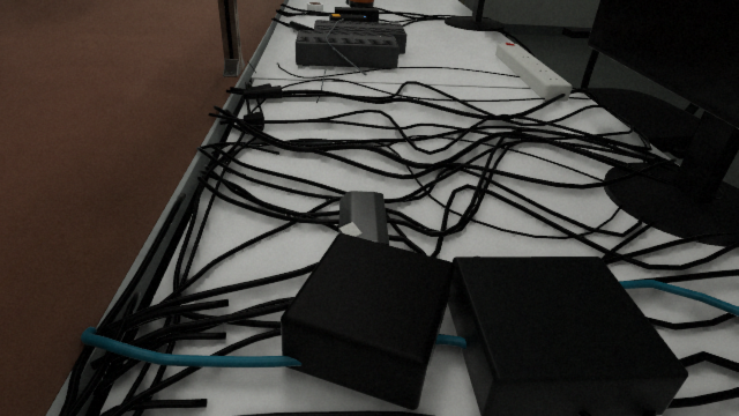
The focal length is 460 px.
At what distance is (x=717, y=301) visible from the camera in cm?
43.1

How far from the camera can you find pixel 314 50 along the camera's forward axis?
102.2cm

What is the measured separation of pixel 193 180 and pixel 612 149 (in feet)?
2.13

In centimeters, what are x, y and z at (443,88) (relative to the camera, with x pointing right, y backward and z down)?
(15.6, -97.4, -25.1)

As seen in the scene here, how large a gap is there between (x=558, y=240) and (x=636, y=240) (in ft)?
0.31

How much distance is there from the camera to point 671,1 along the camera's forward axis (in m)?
0.60

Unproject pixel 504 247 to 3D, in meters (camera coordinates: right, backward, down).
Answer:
(0.149, -0.515, 0.044)

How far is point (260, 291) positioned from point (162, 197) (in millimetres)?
197

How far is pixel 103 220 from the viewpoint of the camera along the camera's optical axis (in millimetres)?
496

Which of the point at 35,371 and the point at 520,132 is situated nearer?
the point at 35,371

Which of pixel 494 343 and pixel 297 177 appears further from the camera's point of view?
pixel 297 177

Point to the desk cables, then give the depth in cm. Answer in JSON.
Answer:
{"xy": [189, 329], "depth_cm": 38.1}

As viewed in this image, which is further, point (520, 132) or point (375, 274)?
point (520, 132)

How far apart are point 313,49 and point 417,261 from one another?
757 mm

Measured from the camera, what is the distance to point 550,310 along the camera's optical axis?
364 millimetres

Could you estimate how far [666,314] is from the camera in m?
0.44

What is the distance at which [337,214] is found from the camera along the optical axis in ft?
1.79

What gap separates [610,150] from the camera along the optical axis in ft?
2.37
